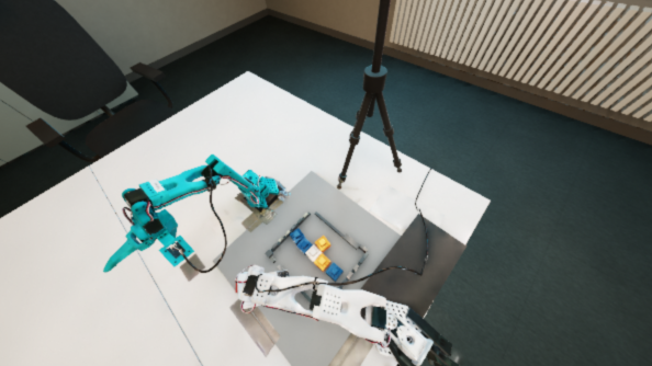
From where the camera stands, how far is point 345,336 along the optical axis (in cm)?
50.2

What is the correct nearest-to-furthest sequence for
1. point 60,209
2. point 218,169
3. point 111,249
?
point 218,169, point 111,249, point 60,209

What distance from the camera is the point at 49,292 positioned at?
586 millimetres

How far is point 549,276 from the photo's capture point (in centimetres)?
120.4

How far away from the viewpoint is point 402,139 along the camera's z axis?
176.3 cm

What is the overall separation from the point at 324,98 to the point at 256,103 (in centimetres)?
126.4

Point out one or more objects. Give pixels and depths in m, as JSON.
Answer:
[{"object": "grey baseplate", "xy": [380, 240], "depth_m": 0.612}]

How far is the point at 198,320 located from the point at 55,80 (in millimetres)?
1584

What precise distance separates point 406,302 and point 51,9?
6.651ft

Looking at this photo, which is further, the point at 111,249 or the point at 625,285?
the point at 625,285

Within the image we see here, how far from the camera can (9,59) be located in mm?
986

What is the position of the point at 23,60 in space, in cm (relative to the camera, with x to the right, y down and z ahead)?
(-151.5, -61.5, 102.0)

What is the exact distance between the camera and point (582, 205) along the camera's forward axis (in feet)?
4.588

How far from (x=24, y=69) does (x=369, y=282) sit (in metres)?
1.885

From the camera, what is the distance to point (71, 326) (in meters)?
0.541

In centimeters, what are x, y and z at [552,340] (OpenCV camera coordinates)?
(104.2, 72.3, 106.6)

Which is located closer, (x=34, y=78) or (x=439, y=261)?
(x=439, y=261)

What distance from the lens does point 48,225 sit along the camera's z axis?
0.697 metres
